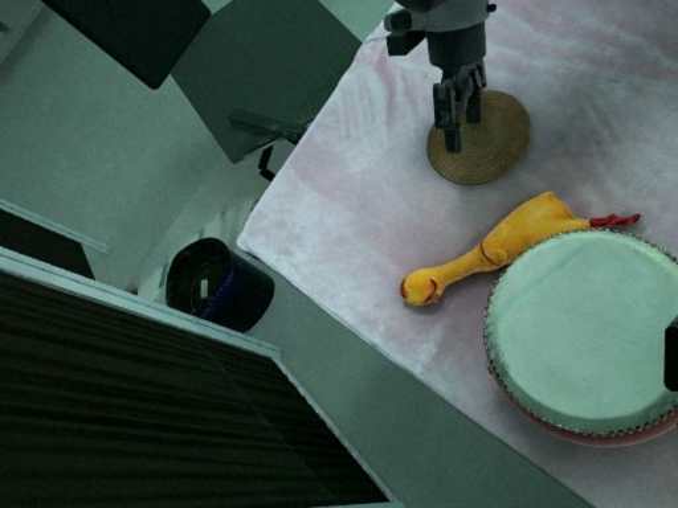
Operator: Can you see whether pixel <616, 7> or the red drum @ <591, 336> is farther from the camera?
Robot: pixel <616, 7>
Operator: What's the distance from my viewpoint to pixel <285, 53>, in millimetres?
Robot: 1543
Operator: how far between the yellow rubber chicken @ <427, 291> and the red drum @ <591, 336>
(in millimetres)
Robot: 245
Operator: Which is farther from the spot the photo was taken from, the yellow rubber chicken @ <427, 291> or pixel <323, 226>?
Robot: pixel <323, 226>
